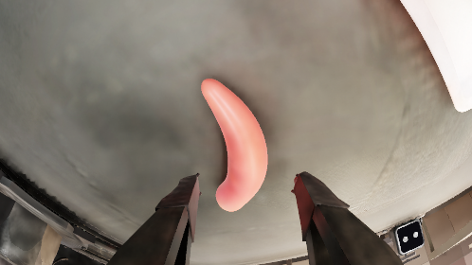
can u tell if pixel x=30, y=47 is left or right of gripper Left, judging by the image.
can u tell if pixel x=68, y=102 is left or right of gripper Left, judging by the image.
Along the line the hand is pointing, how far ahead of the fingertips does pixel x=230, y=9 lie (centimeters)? It's 1.6 cm.
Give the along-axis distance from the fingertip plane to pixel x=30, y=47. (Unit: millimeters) 16 mm more.
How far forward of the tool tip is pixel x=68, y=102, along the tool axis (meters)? Roughly 0.016 m.
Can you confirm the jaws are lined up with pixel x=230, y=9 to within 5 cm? no
